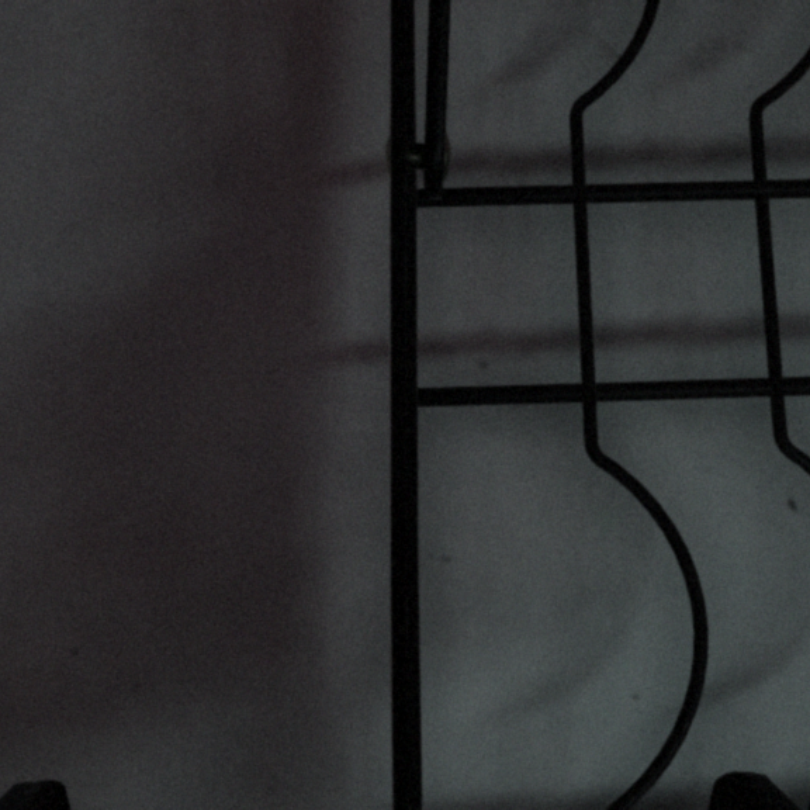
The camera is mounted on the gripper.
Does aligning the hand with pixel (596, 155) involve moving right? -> Yes
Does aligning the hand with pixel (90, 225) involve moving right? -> No
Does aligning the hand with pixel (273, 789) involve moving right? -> No
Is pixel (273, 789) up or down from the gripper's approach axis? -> The gripper should go down.
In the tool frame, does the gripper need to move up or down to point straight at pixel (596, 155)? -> Go up.
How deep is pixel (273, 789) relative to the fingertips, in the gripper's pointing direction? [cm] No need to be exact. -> 6 centimeters or so.
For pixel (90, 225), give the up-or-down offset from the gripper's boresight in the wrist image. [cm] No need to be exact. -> Approximately 2 centimeters up.
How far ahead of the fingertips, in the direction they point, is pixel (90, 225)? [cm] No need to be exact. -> 13 centimeters in the pointing direction.
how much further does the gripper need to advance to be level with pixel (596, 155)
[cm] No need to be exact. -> 14 centimeters from the fingertips.
